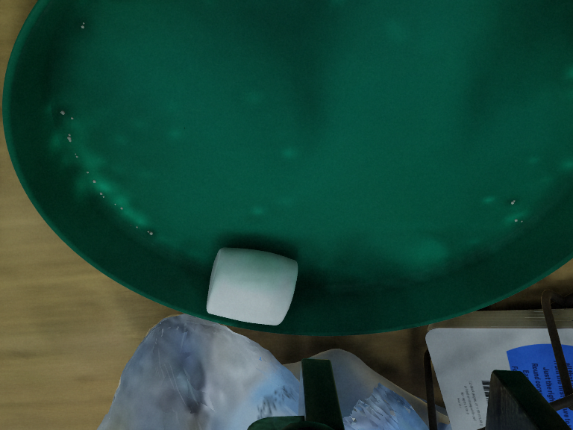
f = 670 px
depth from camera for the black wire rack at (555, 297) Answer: 27.7 centimetres
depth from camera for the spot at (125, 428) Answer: 27.8 centimetres
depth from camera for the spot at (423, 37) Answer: 17.9 centimetres
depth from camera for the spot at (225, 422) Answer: 28.2 centimetres
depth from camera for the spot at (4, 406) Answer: 39.9 centimetres
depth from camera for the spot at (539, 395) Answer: 14.7 centimetres
